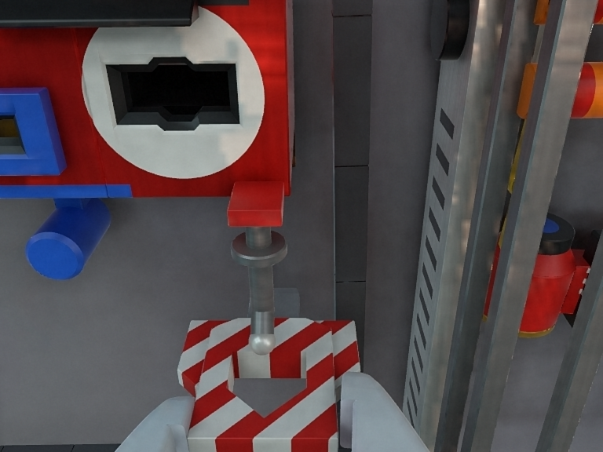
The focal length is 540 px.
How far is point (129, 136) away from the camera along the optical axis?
84 mm

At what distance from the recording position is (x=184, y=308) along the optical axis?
15.5 centimetres

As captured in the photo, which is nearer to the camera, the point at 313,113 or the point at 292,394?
the point at 313,113

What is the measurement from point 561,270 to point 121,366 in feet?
0.416

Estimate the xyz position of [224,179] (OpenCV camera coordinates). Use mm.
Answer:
(-12, -8, 87)

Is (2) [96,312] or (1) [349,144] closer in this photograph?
(1) [349,144]

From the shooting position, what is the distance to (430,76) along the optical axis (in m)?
0.121

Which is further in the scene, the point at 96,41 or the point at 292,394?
the point at 292,394

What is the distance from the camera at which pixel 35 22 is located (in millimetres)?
70

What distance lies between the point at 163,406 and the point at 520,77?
0.249 feet

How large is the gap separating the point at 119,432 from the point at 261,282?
0.124 metres

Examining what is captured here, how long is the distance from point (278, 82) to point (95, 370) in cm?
12.5

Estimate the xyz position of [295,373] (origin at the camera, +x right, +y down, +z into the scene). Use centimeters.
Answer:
(-0.1, 2.9, 10.5)

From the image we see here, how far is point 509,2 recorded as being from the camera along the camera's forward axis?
0.253 feet

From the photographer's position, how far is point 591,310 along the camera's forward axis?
0.083 m

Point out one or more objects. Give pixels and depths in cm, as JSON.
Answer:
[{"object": "slatted metal rack", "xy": [484, 34], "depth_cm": 9.3}, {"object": "blue drawer", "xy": [80, 228], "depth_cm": 11.5}]

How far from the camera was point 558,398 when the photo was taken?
0.094m

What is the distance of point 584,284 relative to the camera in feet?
0.419
